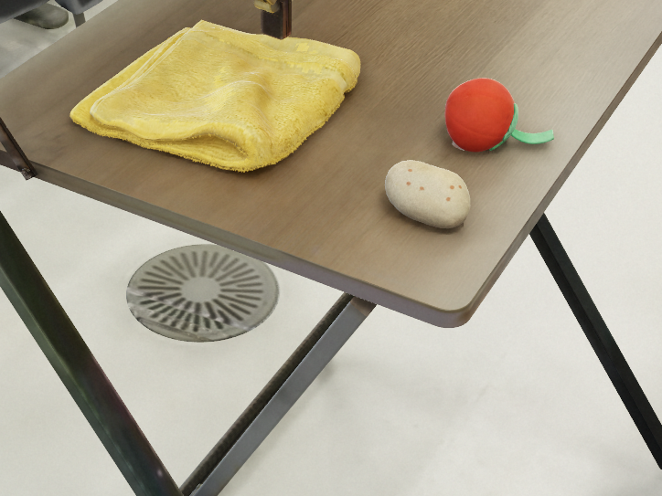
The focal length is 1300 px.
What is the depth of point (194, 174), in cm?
95.5
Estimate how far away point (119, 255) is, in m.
2.028
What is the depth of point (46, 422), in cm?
172.0
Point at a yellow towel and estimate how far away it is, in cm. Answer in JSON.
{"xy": [240, 124], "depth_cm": 94.0}
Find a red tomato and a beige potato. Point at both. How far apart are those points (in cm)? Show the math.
Red tomato: at (487, 108), depth ≈ 94.1 cm
Beige potato: at (404, 184), depth ≈ 88.6 cm
Offset across the image ≈ 8.6 cm
Depth offset = 94.1 - 88.6 = 5.5 cm
Total distance = sqrt(offset across the image^2 + depth offset^2) = sqrt(8.6^2 + 5.5^2) = 10.2 cm
